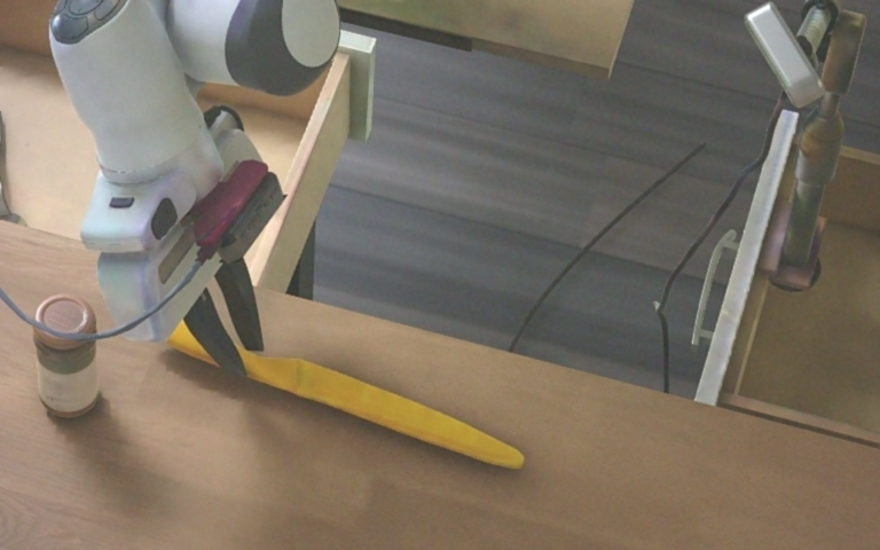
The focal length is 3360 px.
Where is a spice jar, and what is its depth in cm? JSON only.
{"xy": [59, 367], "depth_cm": 263.8}
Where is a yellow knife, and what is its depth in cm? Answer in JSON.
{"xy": [377, 411], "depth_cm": 269.6}
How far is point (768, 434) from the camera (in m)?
2.726
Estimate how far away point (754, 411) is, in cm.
287.5
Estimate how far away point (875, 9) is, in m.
4.276
